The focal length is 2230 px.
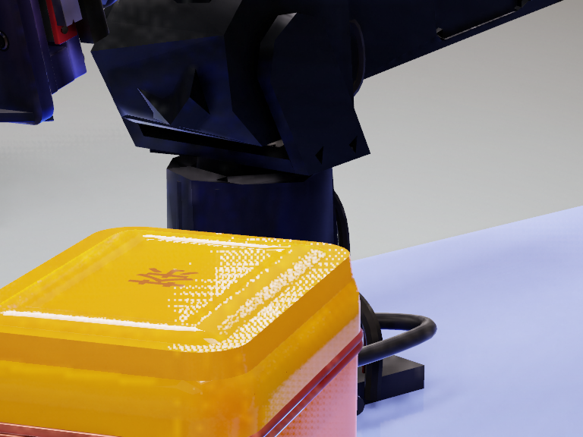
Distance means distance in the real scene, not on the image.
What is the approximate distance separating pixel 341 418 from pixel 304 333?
3.4cm

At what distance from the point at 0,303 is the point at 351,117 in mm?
383

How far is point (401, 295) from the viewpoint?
0.908m

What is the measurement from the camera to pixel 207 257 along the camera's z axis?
1.453 feet

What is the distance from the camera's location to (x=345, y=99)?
0.781 m

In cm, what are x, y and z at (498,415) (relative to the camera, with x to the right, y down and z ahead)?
(7.1, 6.7, 76.4)

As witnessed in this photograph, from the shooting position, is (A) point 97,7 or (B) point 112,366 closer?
(B) point 112,366

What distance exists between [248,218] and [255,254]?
1.112ft

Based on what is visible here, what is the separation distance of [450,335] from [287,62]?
15.5cm

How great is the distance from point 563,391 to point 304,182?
118 mm

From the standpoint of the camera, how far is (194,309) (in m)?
0.407

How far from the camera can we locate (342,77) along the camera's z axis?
0.778m

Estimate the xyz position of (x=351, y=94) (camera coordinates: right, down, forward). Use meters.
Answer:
(0.022, -0.044, 0.799)

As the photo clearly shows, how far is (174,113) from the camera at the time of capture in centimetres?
76.8

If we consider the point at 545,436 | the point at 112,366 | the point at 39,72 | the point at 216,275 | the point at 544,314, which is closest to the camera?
the point at 112,366

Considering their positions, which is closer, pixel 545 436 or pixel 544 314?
pixel 545 436

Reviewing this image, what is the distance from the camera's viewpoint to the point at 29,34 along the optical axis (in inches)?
23.72

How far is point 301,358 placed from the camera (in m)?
0.415

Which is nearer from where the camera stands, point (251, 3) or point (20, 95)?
point (20, 95)

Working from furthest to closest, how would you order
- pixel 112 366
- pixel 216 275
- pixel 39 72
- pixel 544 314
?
pixel 544 314 → pixel 39 72 → pixel 216 275 → pixel 112 366

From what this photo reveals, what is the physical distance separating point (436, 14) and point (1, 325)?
47.1 centimetres

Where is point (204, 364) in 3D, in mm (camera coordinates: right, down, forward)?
(-15, 25, 385)

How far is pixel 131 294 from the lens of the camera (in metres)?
0.416
